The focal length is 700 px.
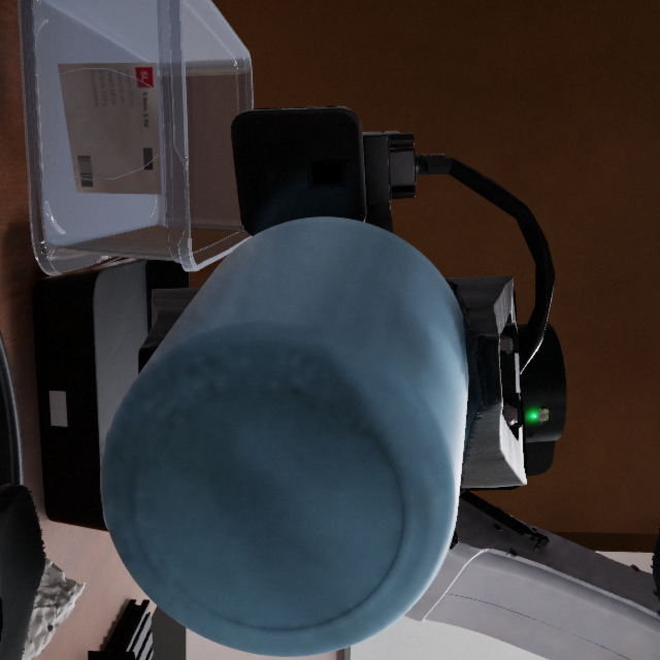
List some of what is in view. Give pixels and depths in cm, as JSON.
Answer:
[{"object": "blue cup", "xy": [213, 479], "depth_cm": 10.5}]

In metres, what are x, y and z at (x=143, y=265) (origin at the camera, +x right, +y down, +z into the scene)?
(-0.185, -0.064, 0.689)

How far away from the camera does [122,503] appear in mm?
108

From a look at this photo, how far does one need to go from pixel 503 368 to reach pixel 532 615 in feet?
0.70

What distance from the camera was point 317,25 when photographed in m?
0.89

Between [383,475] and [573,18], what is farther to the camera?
[573,18]

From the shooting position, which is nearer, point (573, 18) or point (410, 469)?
point (410, 469)

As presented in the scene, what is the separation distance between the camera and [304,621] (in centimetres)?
11.0

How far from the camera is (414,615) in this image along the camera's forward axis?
35.4 cm

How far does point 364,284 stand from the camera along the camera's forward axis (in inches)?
5.10

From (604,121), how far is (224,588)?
915 mm

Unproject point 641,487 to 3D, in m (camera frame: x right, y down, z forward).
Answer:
(0.432, 0.218, 0.963)

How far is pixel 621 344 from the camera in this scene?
0.93 metres

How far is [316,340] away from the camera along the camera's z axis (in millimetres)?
101

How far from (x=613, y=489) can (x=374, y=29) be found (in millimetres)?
696

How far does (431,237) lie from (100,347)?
1.625ft

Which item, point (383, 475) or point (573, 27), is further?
point (573, 27)

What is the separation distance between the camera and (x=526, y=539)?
373mm
